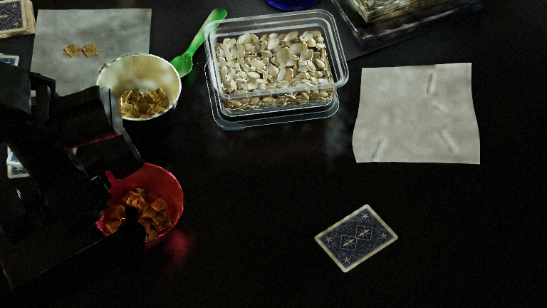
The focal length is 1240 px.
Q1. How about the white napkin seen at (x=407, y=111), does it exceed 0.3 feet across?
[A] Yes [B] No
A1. A

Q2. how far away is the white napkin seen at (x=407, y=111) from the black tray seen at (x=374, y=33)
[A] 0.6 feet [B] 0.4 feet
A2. B

